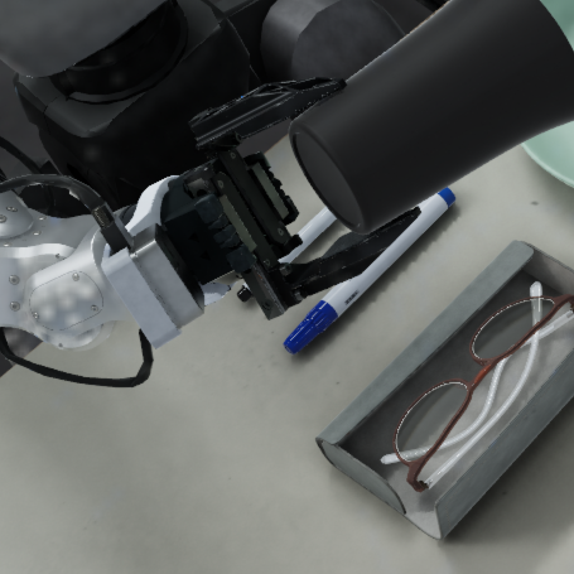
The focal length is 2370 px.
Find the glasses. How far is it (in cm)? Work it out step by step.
Position in the image: (447, 400)
Opposite edges: (407, 465), (555, 297)
Size in pixels = sqrt((555 - 407)^2 + (465 - 297)^2) = 224 px
Physical size: about 11.9 cm
Depth = focal length * physical size / size in pixels = 2370 * 11.9 / 224 = 125.9 cm
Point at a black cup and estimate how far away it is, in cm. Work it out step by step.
Position in the image: (498, 56)
Opposite edges: (326, 207), (556, 22)
Size in pixels = sqrt((556 - 326)^2 + (207 - 22)^2) = 295 px
Physical size: about 13.6 cm
Depth = focal length * physical size / size in pixels = 2370 * 13.6 / 295 = 109.3 cm
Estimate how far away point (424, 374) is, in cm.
126.6
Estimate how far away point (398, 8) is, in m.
2.529
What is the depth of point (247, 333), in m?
1.306
